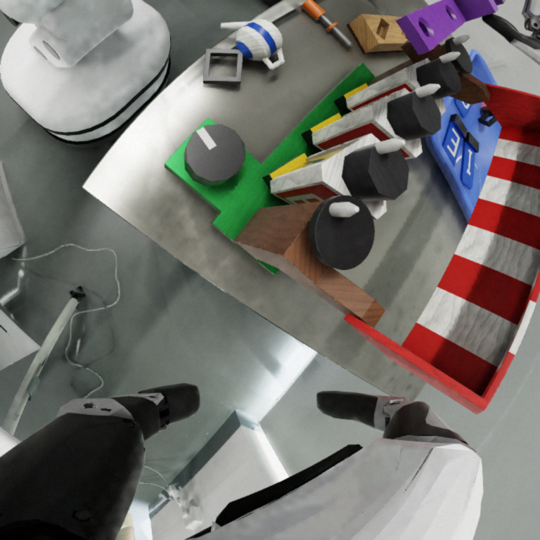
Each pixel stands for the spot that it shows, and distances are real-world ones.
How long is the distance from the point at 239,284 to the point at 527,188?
25.9 cm

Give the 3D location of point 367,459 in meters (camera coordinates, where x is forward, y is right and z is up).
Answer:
(0.034, 0.015, -0.029)

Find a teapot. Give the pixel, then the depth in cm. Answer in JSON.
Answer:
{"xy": [253, 39], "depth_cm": 17.4}

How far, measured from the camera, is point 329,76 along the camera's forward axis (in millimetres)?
240

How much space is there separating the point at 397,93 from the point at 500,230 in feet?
0.384

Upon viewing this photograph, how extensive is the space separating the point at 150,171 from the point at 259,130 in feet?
0.336

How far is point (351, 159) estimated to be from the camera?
0.426ft

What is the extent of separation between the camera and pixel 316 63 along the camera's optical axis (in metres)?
0.232

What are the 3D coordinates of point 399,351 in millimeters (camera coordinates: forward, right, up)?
(116, 61, -38)

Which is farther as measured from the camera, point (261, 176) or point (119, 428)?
point (261, 176)

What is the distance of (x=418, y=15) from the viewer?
0.061 metres

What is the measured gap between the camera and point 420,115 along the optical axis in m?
0.124

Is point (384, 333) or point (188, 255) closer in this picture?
point (188, 255)

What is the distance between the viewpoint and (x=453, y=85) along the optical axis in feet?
0.436

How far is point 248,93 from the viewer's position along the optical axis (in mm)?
216

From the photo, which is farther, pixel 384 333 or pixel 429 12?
pixel 384 333

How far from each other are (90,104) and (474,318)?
2.706 feet

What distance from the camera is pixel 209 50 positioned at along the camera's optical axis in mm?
183

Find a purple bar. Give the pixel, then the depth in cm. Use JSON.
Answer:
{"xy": [440, 13], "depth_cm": 6.6}
